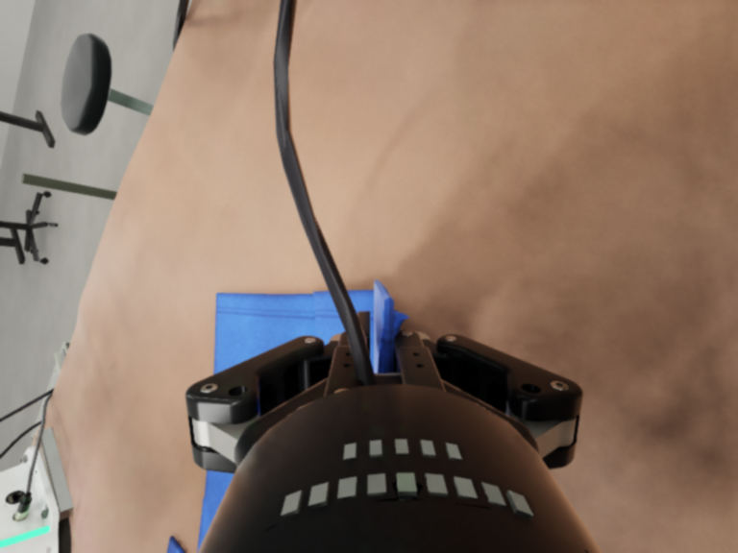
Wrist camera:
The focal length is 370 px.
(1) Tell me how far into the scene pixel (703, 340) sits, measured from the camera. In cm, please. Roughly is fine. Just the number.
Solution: 16
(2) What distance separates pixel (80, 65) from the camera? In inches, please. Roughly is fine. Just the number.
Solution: 55
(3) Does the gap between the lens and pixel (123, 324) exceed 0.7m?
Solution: nope
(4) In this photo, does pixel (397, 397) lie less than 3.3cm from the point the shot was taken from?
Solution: nope
